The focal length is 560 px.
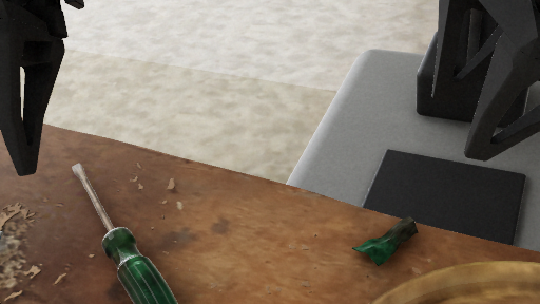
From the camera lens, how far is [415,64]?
1010mm

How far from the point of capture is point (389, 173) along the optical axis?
82.2 cm

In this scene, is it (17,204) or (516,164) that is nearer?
(17,204)

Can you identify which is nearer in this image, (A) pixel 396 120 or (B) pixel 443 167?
(B) pixel 443 167

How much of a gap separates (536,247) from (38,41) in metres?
0.630

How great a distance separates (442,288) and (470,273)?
17 mm

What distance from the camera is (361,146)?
88.3 cm

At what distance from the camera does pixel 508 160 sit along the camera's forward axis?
0.811 meters

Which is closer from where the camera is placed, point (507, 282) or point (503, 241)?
point (507, 282)

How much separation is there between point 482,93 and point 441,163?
1.853ft

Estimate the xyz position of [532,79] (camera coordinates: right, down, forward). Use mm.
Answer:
(116, -32, 250)

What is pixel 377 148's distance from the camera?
34.39 inches

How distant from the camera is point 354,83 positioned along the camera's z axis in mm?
999

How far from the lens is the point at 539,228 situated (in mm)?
721

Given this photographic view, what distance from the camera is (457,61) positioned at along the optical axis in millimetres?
830

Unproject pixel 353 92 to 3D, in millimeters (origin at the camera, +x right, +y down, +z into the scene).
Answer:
(146, -104, 982)

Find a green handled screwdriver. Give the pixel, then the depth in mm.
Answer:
[127, 262], 383 mm
